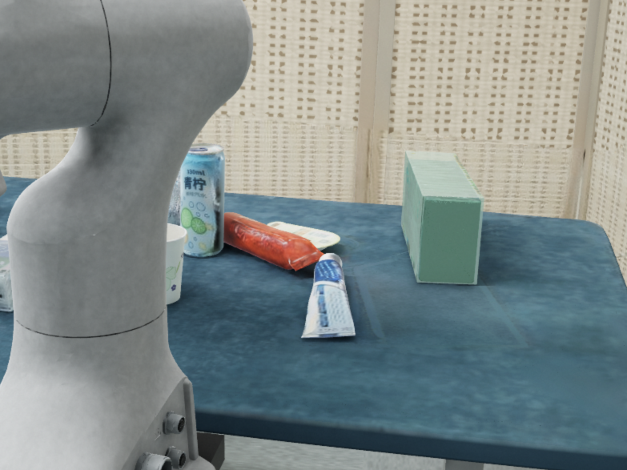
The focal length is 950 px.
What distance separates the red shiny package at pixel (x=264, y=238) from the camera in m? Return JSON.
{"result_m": 1.25}
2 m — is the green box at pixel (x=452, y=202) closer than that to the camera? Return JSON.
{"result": true}
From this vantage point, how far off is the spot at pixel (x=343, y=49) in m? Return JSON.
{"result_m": 2.05}
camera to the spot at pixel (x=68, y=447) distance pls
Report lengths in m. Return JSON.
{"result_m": 0.64}
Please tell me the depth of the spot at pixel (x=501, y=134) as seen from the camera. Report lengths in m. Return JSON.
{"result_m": 2.12}
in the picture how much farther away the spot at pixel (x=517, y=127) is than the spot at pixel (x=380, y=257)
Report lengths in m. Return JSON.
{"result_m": 0.82}
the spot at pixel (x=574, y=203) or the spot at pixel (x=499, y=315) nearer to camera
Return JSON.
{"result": "spot at pixel (x=499, y=315)"}
